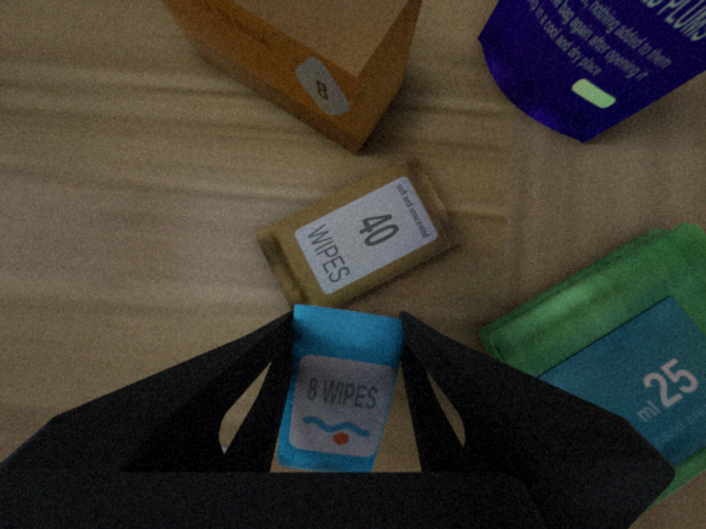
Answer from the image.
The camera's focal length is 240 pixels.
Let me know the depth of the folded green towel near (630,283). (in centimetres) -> 16.2 centimetres
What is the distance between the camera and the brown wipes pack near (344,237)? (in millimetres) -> 164 millimetres
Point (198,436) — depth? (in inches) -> 1.8 inches
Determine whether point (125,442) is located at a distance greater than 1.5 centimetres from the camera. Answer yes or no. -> Yes
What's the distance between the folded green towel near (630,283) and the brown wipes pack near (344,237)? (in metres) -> 0.191 metres
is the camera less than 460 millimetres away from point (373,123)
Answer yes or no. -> Yes
